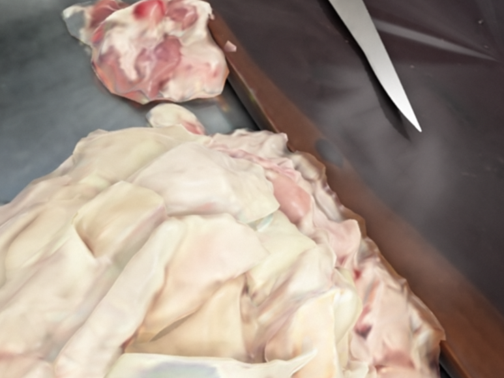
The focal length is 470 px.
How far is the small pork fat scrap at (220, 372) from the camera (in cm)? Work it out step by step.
Physical size ≈ 6.9 cm
Edge pixels: (104, 376), (297, 370)
Size in pixels = √((297 - 104)² + (376 - 370)²) = 193 px
Depth = focal length · physical size / size in pixels = 470 · 6.9 / 193 = 16.8 cm
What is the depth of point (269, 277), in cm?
20.6
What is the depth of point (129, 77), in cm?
35.2
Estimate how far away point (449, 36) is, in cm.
38.3
